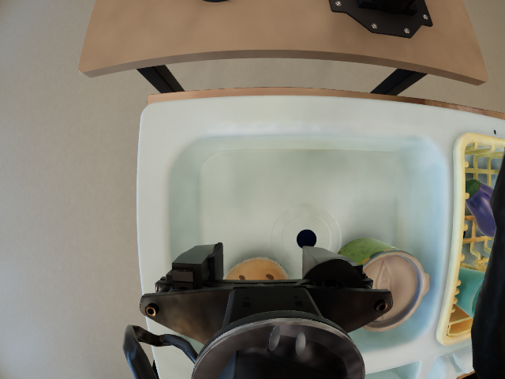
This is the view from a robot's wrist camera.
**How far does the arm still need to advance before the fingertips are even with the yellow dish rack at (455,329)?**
6 millimetres.

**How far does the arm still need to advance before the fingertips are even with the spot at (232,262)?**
69 millimetres.

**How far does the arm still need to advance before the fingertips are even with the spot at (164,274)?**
12 millimetres.

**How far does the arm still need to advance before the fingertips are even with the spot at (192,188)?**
56 millimetres.

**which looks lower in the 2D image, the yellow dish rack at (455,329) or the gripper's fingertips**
The yellow dish rack at (455,329).

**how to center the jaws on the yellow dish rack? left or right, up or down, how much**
Right 174 millimetres, then down 78 millimetres.

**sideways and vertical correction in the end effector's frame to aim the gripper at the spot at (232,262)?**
Left 24 millimetres, then down 17 millimetres.

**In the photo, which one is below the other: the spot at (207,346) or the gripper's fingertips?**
The spot at (207,346).

